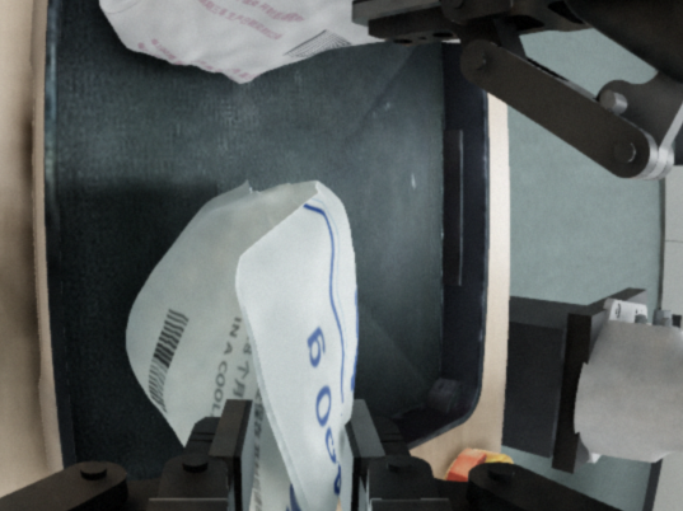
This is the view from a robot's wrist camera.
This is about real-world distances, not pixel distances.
Can you estimate how far point [55, 352] is from point [482, 426]?
It comes to 37.1 cm.
Which of point [55, 352] and point [482, 426] is at the greater distance from the camera?
point [482, 426]
depth from camera for point [108, 3]
About 20.1 cm from the camera.
Do you think point [318, 299] or point [242, 27] is closer to the camera?
The closer one is point [318, 299].
Range to point [127, 36]?
20.3 cm from the camera.
Find the distance between point [677, 14] and the camera.
Roughly 11.5 cm from the viewpoint.
